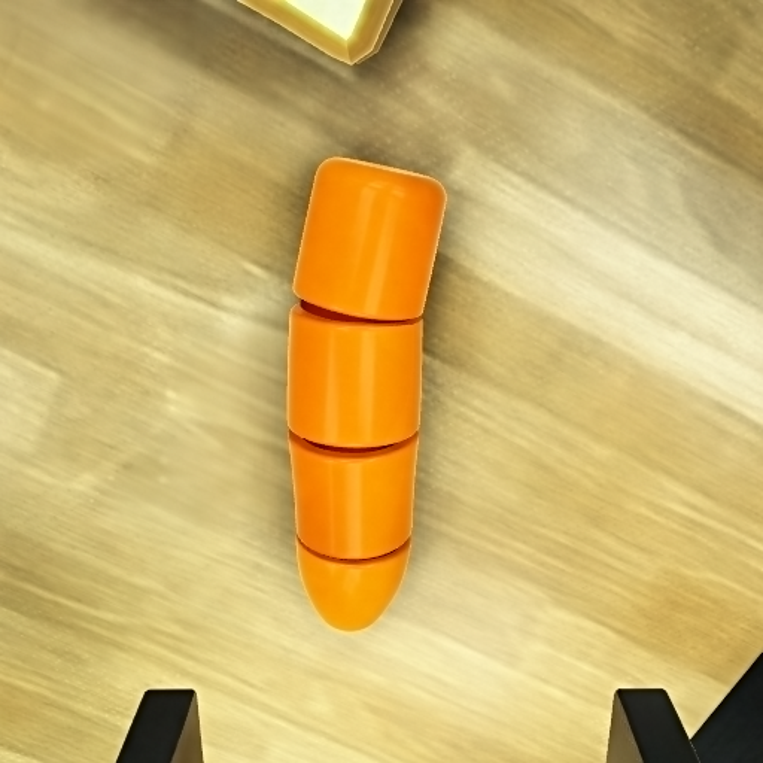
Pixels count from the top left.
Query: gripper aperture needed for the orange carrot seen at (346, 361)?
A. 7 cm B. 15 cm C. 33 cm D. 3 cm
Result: D
